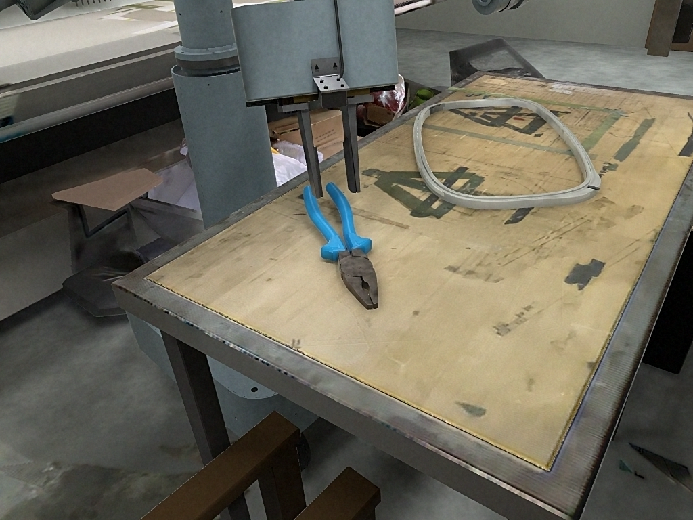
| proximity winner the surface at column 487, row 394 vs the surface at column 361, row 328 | The surface at column 487, row 394 |
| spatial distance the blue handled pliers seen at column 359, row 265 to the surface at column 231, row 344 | 140 millimetres |
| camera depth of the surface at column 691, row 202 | 601 millimetres |
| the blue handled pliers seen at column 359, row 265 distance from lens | 510 millimetres |
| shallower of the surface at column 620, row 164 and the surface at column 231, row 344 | The surface at column 231, row 344 |
